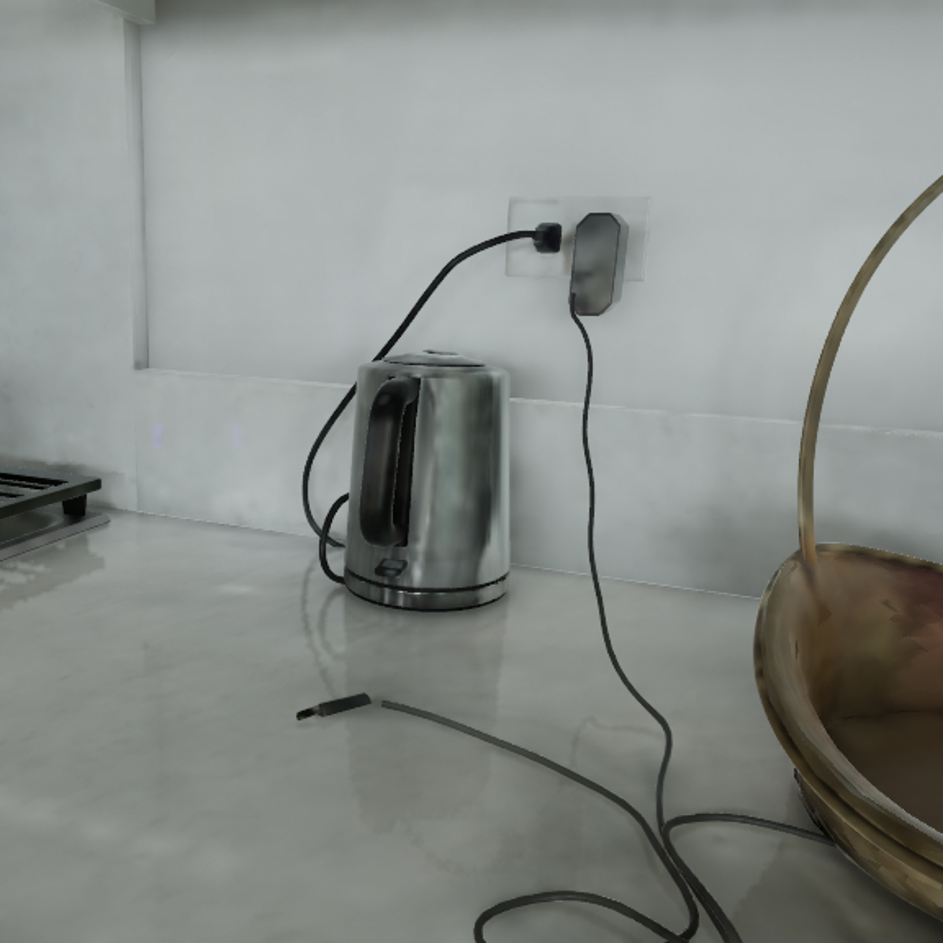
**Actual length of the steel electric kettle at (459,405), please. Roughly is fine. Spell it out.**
nineteen centimetres

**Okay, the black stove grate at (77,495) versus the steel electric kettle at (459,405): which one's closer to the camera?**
the steel electric kettle

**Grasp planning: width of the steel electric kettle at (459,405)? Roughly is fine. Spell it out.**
thirteen centimetres

